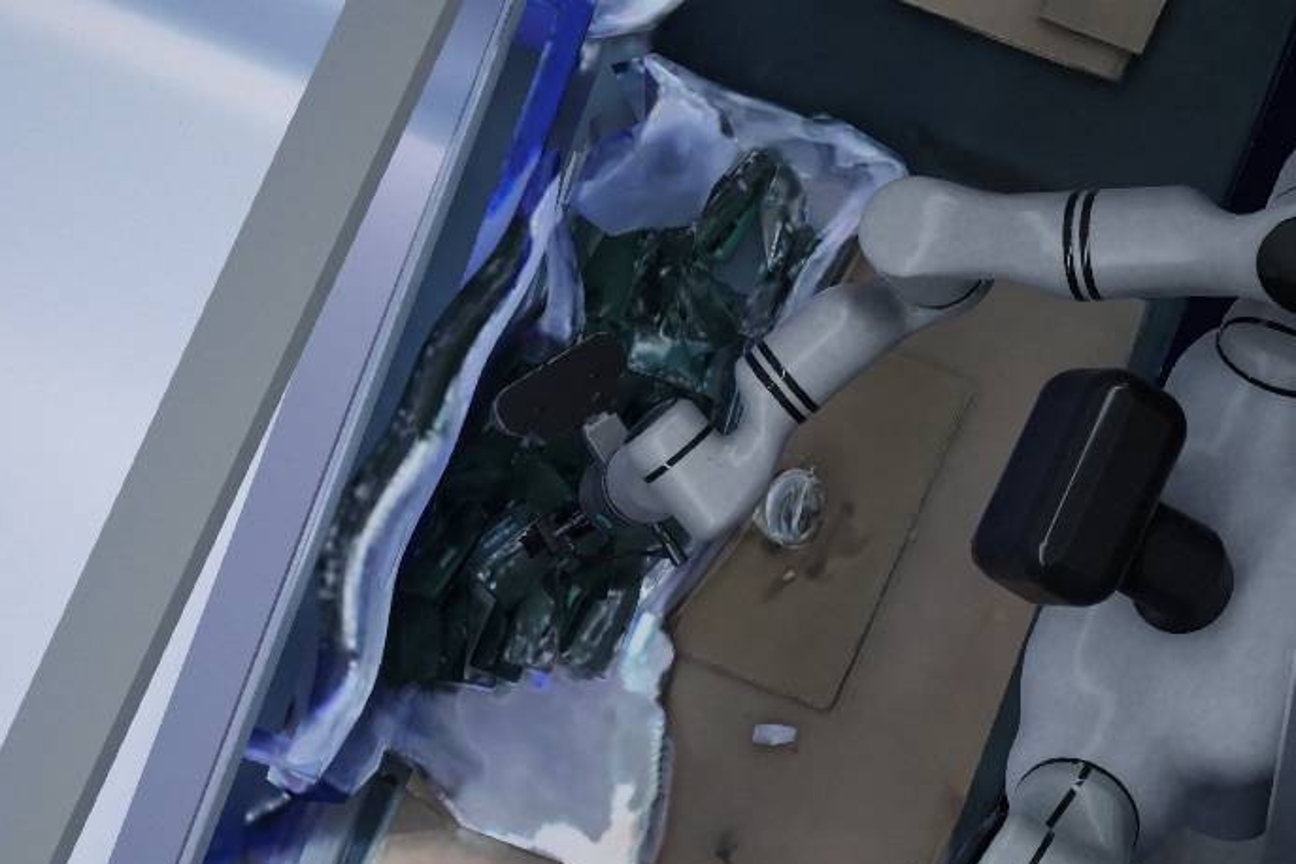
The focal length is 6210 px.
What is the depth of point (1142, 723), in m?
3.918
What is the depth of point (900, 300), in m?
4.012
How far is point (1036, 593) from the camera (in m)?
3.855
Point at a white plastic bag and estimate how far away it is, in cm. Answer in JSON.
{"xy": [608, 749], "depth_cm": 435.9}
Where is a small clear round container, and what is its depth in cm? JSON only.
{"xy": [797, 504], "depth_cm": 434.9}
